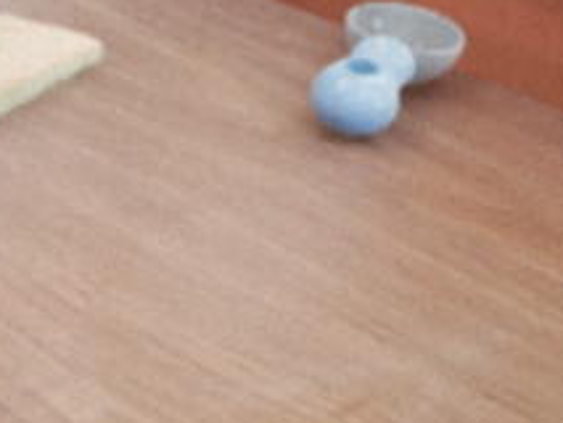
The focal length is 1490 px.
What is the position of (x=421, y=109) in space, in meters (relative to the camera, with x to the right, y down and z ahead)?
(0.041, -0.030, 0.435)

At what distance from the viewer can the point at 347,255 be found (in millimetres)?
331

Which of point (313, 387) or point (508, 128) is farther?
point (508, 128)

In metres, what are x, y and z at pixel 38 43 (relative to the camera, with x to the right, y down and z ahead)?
(-0.067, -0.046, 0.403)

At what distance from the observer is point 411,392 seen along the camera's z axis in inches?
10.97

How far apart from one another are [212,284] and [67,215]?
1.58 inches

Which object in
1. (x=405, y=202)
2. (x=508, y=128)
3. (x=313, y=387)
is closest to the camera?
(x=313, y=387)

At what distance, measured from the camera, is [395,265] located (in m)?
0.330

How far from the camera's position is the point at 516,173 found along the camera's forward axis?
39.9 centimetres

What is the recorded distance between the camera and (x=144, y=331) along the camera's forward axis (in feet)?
0.924

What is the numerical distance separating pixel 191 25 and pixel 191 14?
1.2 cm

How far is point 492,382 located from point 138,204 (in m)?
0.094

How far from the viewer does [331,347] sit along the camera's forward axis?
0.289 m

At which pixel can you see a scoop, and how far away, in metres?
(360, 80), 0.394 metres

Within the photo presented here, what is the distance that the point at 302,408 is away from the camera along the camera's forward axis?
0.266m

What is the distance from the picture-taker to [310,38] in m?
0.484

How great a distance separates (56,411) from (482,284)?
11.5 cm
